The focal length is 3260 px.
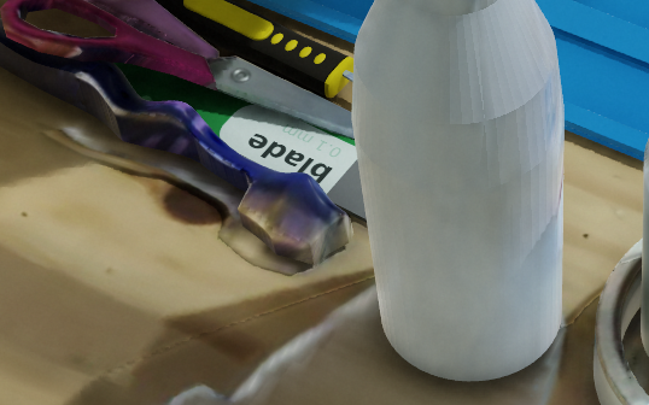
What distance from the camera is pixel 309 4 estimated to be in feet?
3.503

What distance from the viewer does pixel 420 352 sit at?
0.960 m

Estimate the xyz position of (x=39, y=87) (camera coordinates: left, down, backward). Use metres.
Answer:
(0.093, -0.037, -1.055)

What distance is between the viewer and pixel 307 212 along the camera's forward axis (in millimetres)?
994

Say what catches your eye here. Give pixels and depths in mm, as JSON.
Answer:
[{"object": "wash bottle", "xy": [454, 152], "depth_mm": 880}, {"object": "pink scissors", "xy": [164, 43], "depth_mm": 1042}]

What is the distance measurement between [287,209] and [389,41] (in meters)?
0.135

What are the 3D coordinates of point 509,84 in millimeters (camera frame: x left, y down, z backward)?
(-49, -31, -872)

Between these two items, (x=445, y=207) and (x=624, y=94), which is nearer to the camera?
(x=445, y=207)

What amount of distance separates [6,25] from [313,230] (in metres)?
0.124

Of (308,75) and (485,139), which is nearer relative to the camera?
(485,139)

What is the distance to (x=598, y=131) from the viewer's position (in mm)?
1024

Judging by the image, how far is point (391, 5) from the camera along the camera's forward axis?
2.848ft

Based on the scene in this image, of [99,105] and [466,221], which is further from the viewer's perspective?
[99,105]

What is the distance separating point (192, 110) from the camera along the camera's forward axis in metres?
1.021

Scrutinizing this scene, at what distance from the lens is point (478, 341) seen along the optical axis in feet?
3.109

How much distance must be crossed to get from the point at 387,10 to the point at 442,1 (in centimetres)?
2.1

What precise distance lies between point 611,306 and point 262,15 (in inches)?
6.80

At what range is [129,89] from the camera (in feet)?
3.388
